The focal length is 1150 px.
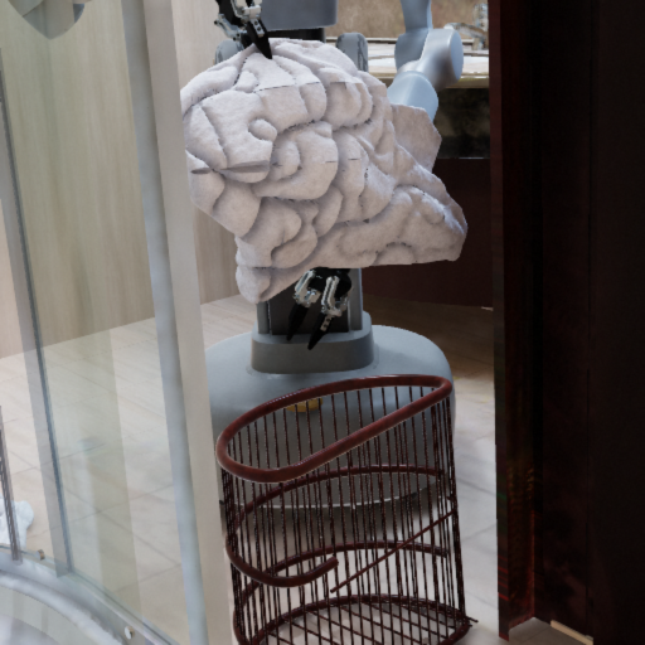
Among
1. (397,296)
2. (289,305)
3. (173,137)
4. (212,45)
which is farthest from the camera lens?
(212,45)

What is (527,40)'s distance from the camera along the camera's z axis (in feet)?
5.224

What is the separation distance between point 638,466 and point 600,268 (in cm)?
28.3

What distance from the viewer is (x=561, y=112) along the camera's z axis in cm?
158.4

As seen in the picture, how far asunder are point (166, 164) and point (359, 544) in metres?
0.885

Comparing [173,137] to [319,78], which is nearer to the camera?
[173,137]

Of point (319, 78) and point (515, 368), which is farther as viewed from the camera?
point (515, 368)

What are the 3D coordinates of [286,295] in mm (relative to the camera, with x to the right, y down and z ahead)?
(-69, -52, 2228)

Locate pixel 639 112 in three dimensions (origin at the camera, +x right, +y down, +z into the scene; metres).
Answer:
(0.404, -0.268, 1.472)

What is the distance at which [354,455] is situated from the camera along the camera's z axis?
2.127 meters

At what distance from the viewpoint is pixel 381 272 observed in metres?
2.893

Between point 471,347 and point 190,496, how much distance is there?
1889 millimetres

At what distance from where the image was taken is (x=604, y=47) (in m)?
1.490

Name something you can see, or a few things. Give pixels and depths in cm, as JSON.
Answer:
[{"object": "white towel", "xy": [276, 187], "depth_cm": 143.4}, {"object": "reddish-brown basket", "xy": [386, 423], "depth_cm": 162.3}]

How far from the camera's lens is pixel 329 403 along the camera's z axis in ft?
6.999

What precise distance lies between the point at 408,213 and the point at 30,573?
818 mm

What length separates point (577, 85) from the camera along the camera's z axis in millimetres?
1552

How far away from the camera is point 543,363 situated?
5.650 feet
